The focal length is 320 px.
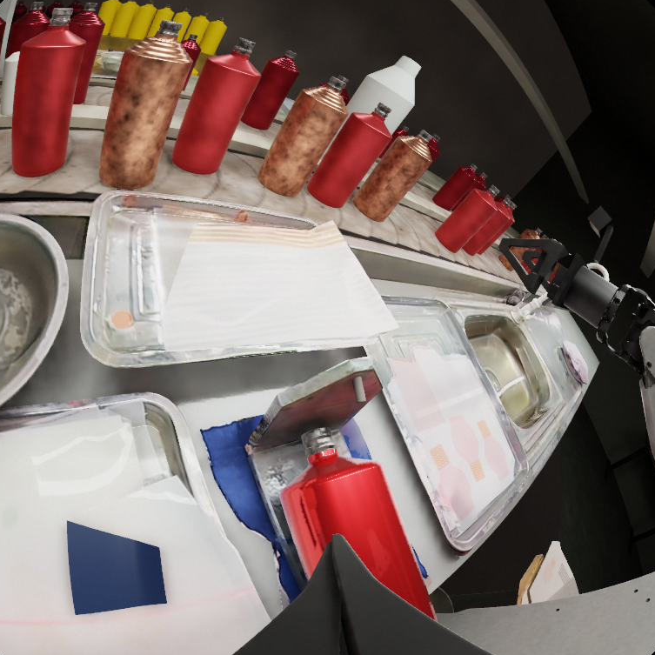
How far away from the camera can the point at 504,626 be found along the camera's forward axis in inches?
6.59

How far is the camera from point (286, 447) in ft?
0.879

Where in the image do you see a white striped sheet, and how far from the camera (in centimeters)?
(320, 297), 32.7 centimeters

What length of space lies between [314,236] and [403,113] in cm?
38.6

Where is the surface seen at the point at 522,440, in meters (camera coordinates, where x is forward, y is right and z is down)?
(0.486, 0.362, 0.209)

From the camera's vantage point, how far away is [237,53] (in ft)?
0.933

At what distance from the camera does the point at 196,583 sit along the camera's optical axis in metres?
0.156

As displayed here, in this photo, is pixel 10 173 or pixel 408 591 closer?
pixel 408 591

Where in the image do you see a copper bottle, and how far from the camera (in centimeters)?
(143, 133), 25.7 centimeters

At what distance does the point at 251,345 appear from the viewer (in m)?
0.255

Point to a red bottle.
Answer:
(223, 110)

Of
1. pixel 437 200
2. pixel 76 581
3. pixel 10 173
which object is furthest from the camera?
pixel 437 200

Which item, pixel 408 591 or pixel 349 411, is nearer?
pixel 408 591

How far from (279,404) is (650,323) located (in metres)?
0.380

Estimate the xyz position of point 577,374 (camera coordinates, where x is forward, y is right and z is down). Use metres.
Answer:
(0.923, 0.934, 0.174)

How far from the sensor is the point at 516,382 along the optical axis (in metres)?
0.764

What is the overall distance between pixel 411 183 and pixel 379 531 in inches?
21.90

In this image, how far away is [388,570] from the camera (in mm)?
160

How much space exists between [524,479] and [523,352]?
52.6cm

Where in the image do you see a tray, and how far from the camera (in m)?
(129, 292), 0.231 m

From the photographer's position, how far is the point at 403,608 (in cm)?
3.7
